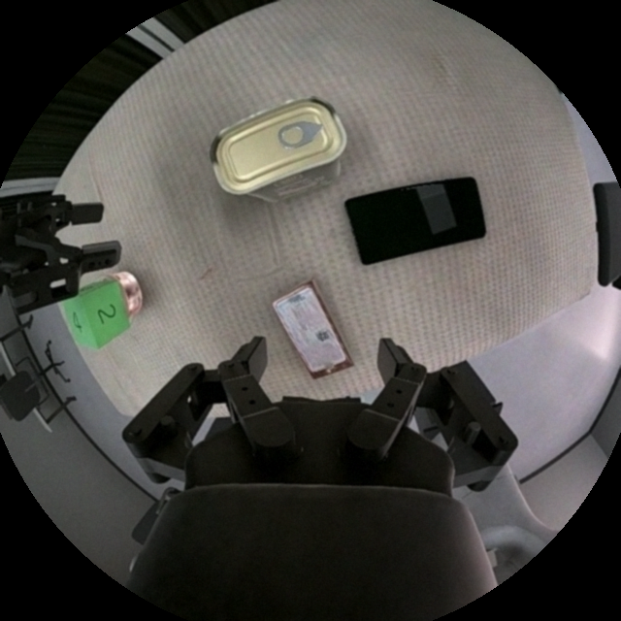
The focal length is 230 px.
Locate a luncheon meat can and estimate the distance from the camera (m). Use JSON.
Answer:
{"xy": [265, 167], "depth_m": 0.141}

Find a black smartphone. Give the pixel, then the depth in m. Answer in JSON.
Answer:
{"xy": [384, 231], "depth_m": 0.222}

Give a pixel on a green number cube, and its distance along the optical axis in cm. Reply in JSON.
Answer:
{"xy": [90, 318], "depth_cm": 18.7}

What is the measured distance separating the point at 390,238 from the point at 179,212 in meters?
0.26

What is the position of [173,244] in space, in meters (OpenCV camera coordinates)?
(-0.182, -0.088, 0.259)

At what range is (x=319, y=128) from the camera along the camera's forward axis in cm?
12.5

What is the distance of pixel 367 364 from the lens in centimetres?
29.5

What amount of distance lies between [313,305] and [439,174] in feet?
0.69

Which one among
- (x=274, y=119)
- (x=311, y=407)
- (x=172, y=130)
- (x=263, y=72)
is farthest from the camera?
(x=172, y=130)

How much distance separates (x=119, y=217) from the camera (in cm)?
24.9

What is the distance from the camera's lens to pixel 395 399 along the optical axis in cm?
7.2

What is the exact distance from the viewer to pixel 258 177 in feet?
0.47

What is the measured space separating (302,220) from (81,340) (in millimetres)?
332

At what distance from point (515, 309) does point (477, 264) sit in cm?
10.8

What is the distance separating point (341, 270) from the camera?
9.95 inches

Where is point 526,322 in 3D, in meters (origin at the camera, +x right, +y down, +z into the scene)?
(0.336, 0.019, 0.245)

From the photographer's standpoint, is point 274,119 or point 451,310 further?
point 451,310

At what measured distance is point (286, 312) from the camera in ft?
0.83

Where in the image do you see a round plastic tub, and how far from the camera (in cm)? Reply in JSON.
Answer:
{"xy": [125, 278], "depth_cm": 26.1}

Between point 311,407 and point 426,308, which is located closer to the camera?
point 311,407

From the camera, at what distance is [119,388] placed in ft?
1.32
